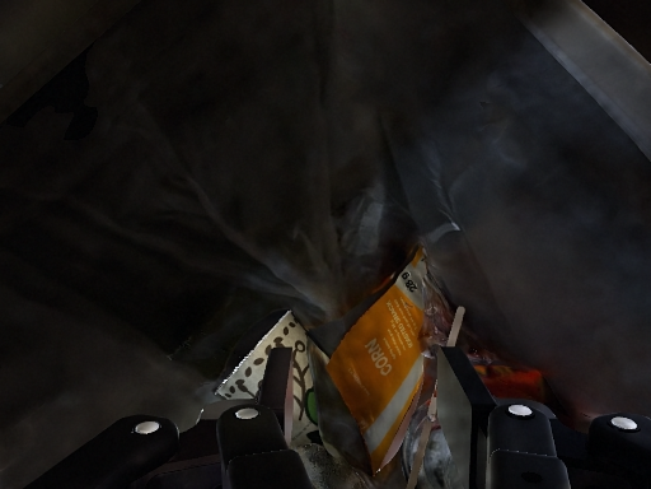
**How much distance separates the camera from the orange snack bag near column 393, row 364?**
397 mm

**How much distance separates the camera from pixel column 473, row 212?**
324 mm

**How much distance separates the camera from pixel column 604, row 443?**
111 mm

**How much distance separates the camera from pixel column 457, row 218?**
355 mm

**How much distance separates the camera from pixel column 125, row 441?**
109 mm

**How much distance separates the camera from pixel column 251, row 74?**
373 mm

